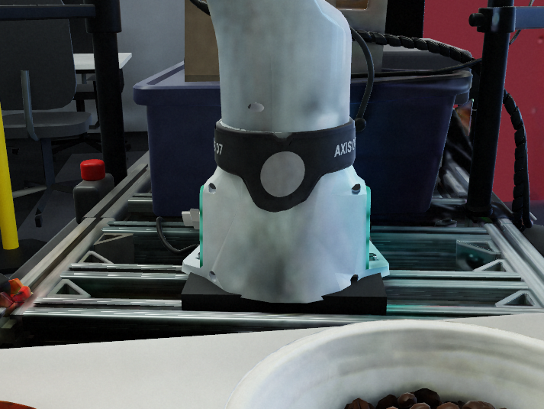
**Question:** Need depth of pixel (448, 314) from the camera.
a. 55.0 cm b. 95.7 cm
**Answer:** a.

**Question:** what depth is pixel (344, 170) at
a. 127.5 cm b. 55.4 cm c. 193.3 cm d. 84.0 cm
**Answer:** b.

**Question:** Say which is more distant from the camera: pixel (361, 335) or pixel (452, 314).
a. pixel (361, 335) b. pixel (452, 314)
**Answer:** b.

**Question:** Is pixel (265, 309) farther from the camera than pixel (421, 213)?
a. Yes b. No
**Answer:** b.

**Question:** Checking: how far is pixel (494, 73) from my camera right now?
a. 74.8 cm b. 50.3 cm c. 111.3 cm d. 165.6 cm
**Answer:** a.

